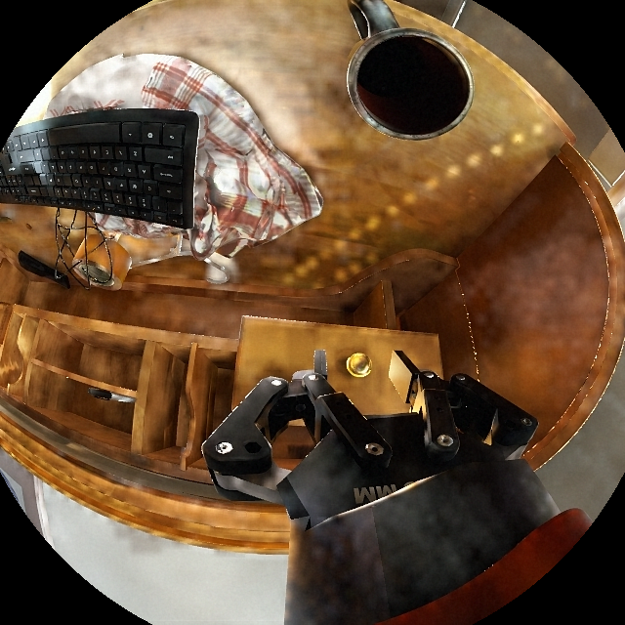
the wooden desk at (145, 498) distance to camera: 15.7 centimetres
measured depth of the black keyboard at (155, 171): 16.4 centimetres
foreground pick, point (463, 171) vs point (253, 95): point (253, 95)
